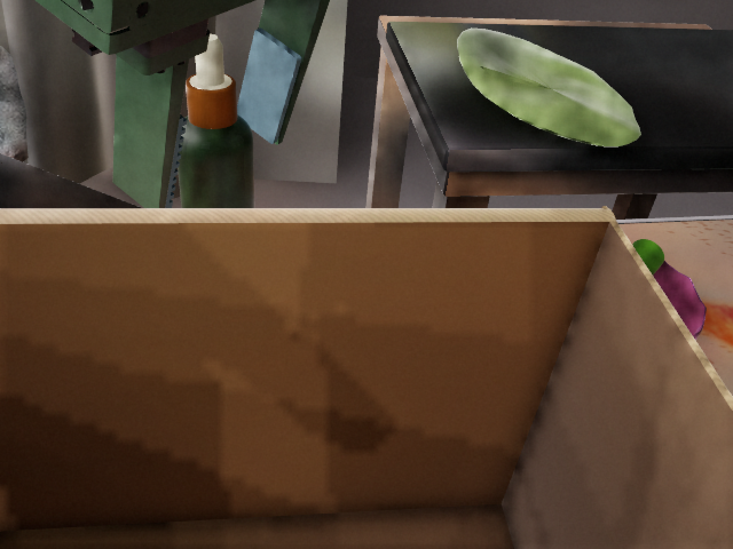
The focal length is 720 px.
<question>Of the two, the spot at (635, 350) and the spot at (136, 73), which one is farther back?</question>
<answer>That's the spot at (136, 73).</answer>
<question>Which one is more in the foreground, the spot at (639, 320) or the spot at (182, 82)?</question>
<answer>That's the spot at (639, 320).</answer>
<question>In three-dimensional space, how far apart are the spot at (182, 82) and the spot at (87, 199)?</question>
<answer>It comes to 69.8 cm.</answer>
<question>Which is further into the scene, the spot at (87, 199) or the spot at (679, 406)?</question>
<answer>It's the spot at (87, 199).</answer>
<question>I'd like the distance from the camera to the spot at (455, 272).</question>
<answer>It's 16.6 cm away.</answer>
